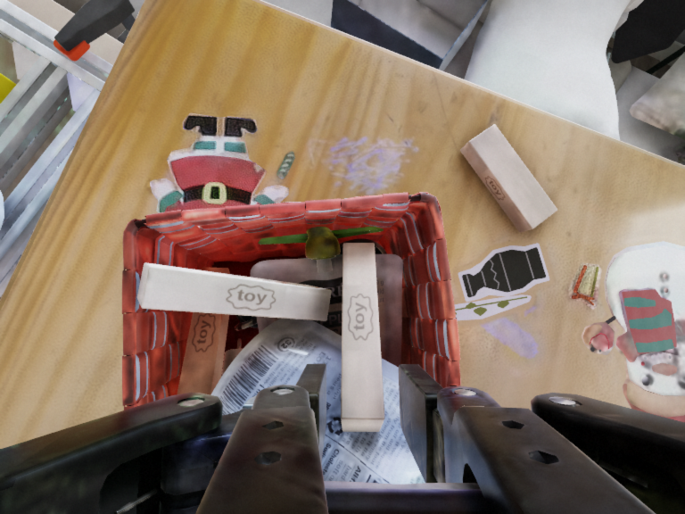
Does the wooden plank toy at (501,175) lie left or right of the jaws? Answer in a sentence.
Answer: From the hand's current position, the wooden plank toy at (501,175) is to the right.
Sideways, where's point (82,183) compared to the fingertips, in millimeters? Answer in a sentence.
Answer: The side-to-side move that centers the gripper on point (82,183) is 175 mm to the left.
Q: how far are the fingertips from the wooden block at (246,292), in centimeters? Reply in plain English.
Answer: Straight-line range from the fingertips to the wooden block at (246,292): 5.8 cm.
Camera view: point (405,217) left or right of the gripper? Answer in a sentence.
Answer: In this image, point (405,217) sits on the gripper's right.
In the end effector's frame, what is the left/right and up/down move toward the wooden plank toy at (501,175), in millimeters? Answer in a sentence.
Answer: To line the gripper up with the wooden plank toy at (501,175) in its own frame, it should move 103 mm to the right and 116 mm up.
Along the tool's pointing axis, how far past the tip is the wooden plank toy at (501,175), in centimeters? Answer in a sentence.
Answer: Depth-wise, along the approach, the wooden plank toy at (501,175) lies in front of the fingers by 10.0 cm.
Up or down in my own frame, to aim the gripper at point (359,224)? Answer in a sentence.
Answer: For pointing at point (359,224), the required vertical shift in the end effector's frame is up.
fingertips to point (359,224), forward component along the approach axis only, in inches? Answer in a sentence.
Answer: The forward offset of point (359,224) from the gripper's fingertips along the approach axis is 2.5 in.
